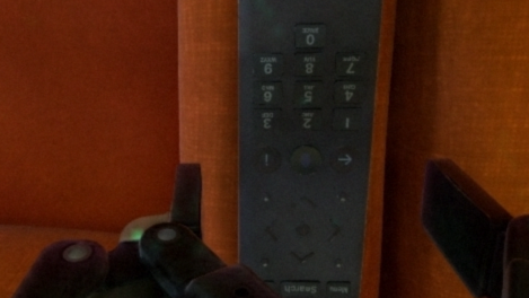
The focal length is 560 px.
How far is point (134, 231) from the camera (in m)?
0.13
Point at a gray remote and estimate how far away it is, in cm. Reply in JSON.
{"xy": [297, 88], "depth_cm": 18.2}
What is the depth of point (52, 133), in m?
0.43
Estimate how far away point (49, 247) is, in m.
0.12
